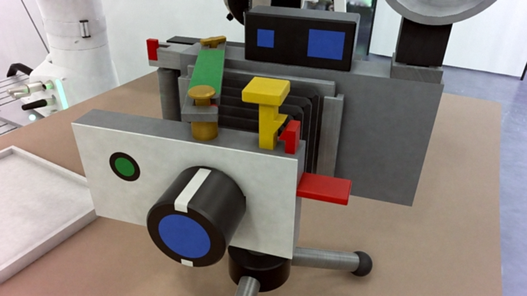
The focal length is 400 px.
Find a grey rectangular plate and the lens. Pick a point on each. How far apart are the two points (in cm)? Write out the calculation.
Grey rectangular plate: pixel (150, 160), depth: about 17.6 cm
Lens: pixel (215, 215), depth: about 14.9 cm
Offset across the image: about 3.8 cm
Depth offset = 17.6 - 14.9 = 2.7 cm
Total distance = sqrt(offset across the image^2 + depth offset^2) = sqrt(3.8^2 + 2.7^2) = 4.7 cm
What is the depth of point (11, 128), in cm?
80.8
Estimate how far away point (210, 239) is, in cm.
15.2
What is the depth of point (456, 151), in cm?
52.0
